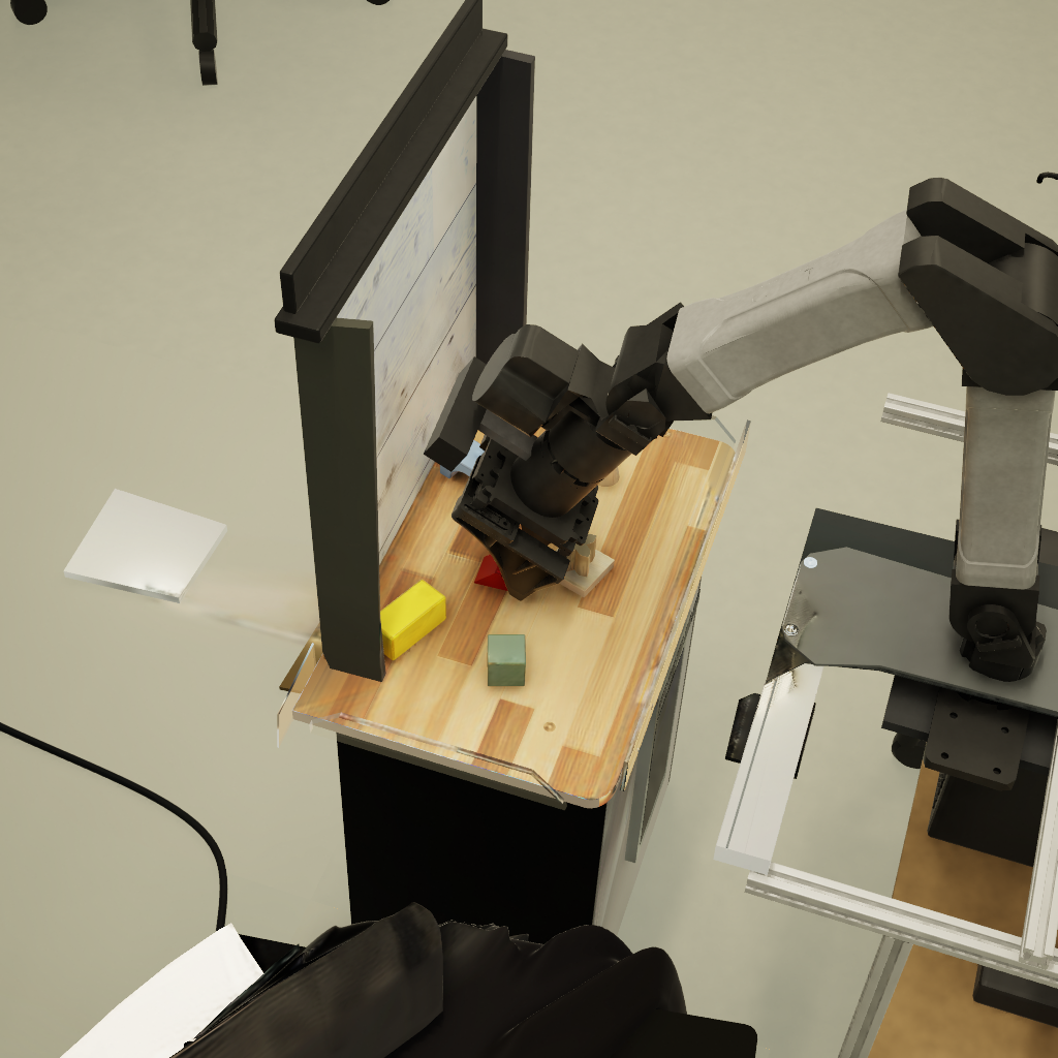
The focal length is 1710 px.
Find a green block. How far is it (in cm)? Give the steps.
Position in the image: (505, 670)
Endpoints: (506, 634), (506, 685)
Apparent span = 685 - 634 = 51 px
True span ~ 4.0 cm
Depth = focal length * true span / apparent span = 1710 * 4.0 / 51 = 134.1 cm
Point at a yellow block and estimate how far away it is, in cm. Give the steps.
Position in the image: (417, 607)
Endpoints: (394, 600), (423, 636)
Apparent span = sqrt((423 - 394)**2 + (636 - 600)**2) = 46 px
True span ~ 3.8 cm
Depth = focal length * true span / apparent span = 1710 * 3.8 / 46 = 141.3 cm
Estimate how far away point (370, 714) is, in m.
1.313
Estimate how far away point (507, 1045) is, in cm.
115.2
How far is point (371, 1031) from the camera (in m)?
1.149
